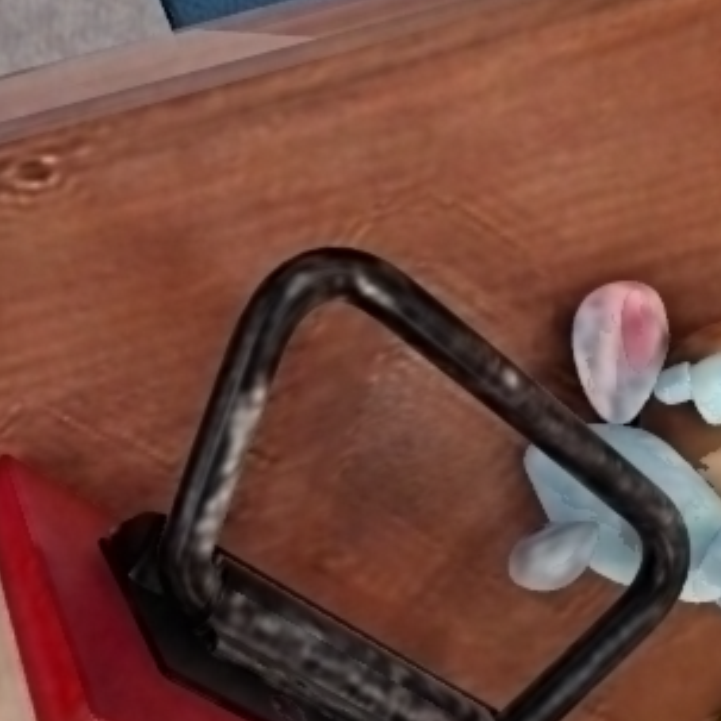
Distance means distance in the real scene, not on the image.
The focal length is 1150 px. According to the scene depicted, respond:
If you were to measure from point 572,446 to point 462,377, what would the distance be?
0.025 meters

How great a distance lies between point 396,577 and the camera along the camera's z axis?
0.236 m

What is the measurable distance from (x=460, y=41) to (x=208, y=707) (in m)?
0.125

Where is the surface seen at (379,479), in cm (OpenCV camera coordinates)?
(0.4, 2.4, 22.8)

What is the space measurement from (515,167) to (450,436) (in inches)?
2.11

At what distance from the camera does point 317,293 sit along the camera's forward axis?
0.165 meters

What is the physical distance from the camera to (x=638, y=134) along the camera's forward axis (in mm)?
230

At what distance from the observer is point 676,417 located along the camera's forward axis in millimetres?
229

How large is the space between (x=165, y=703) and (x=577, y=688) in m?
0.092

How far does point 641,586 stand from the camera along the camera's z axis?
8.33 inches

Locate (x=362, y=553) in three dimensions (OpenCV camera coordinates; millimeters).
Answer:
(0, 39, 232)

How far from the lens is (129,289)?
0.197 m

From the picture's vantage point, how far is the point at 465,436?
0.766 feet

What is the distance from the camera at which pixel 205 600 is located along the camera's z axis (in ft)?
0.555
